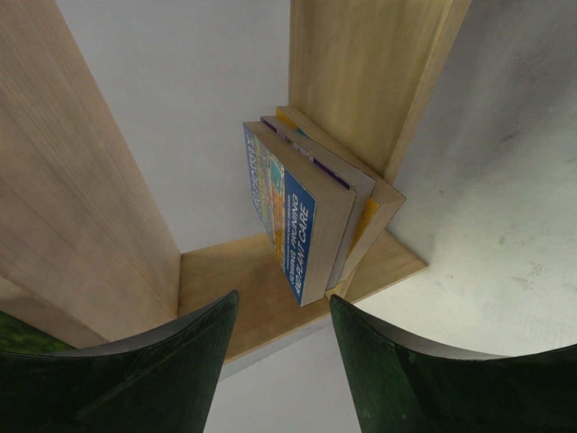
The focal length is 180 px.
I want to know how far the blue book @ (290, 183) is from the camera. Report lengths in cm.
About 12.9 centimetres.
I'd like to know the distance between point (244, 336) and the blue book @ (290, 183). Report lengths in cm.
About 21.2 centimetres.
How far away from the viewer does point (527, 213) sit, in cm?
About 20.9 centimetres.
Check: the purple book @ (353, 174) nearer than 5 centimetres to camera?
No.
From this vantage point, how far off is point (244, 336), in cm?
About 23.0 centimetres.
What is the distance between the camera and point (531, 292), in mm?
About 220 millimetres.
